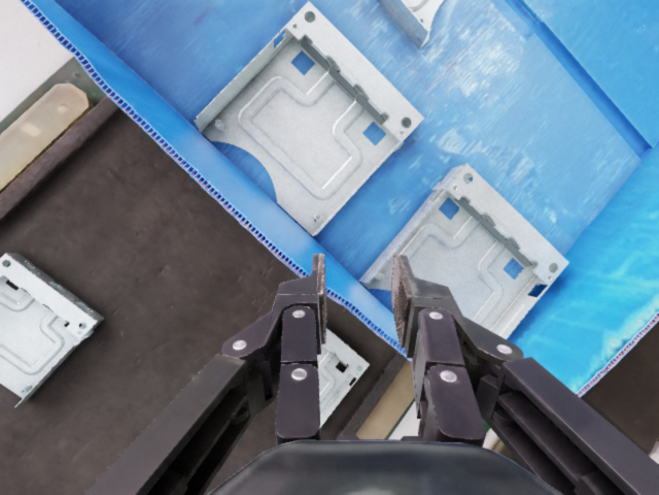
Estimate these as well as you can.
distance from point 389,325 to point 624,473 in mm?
160 millimeters

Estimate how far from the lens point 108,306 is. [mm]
421 millimeters

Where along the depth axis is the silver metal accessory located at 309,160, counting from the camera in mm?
275 millimeters

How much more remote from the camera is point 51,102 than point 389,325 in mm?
185 millimeters

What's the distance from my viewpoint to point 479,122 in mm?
293 millimeters

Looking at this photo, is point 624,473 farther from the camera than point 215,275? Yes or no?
No

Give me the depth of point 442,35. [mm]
286 millimeters

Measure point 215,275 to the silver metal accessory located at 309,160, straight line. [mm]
239 millimeters

